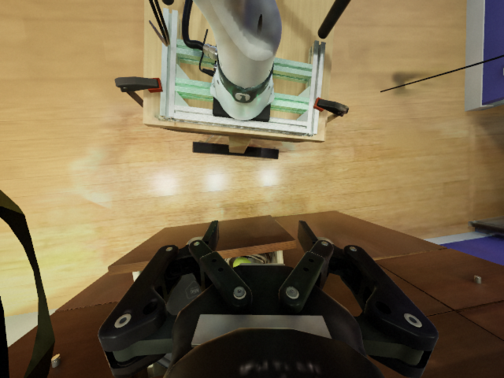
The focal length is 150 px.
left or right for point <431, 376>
right
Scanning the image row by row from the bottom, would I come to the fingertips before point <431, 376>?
no
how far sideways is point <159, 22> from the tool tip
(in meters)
0.146 m to the left
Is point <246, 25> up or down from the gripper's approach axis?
up
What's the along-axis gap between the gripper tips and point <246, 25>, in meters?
0.098 m
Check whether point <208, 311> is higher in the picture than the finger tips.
no
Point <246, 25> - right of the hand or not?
no
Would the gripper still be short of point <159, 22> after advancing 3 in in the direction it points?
yes
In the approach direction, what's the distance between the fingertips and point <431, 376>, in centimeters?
0.7 cm
